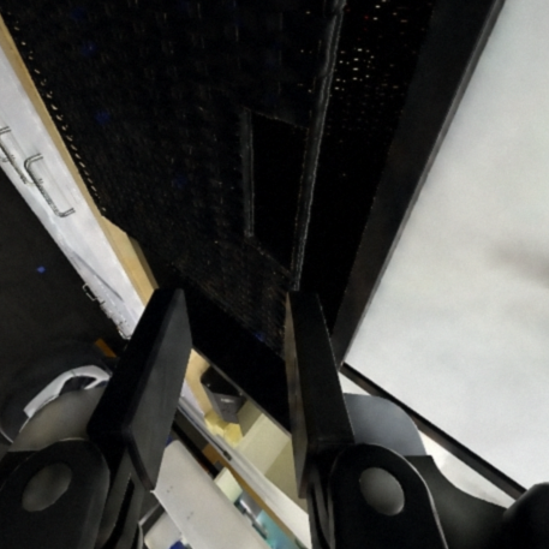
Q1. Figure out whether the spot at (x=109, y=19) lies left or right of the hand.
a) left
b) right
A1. a

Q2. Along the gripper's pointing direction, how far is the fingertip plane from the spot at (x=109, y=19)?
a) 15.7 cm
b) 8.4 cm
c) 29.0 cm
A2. a

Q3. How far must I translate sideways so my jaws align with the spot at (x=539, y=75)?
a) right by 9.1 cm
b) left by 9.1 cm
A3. a

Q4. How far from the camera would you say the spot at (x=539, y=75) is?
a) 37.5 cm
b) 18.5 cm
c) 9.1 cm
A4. c

